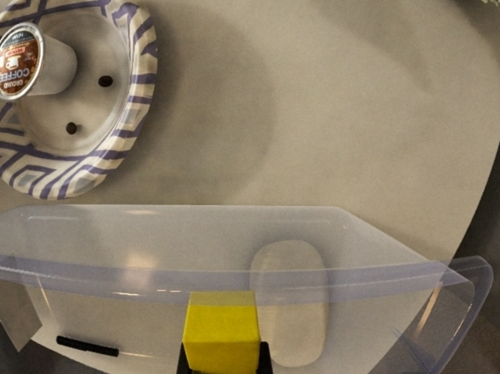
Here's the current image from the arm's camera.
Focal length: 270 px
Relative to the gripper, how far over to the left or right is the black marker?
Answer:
left: 13.3 cm
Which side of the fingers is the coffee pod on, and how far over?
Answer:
left: 10.7 cm
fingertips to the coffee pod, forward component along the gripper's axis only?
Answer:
3.5 cm
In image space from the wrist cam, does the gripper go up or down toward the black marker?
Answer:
down
